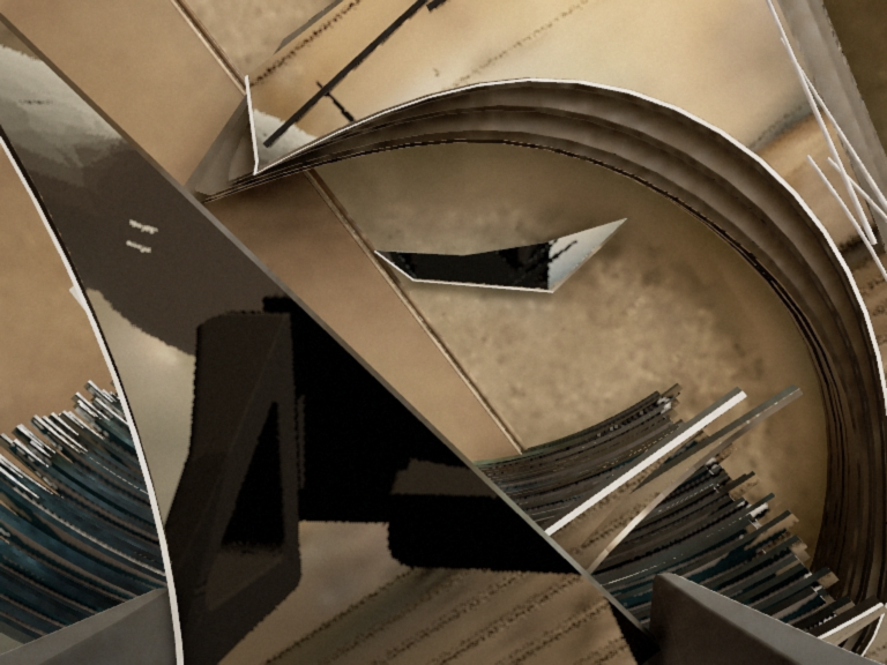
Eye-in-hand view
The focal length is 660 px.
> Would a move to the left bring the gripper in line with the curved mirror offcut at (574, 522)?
no
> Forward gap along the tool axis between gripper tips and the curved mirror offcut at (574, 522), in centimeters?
around 2.8 cm
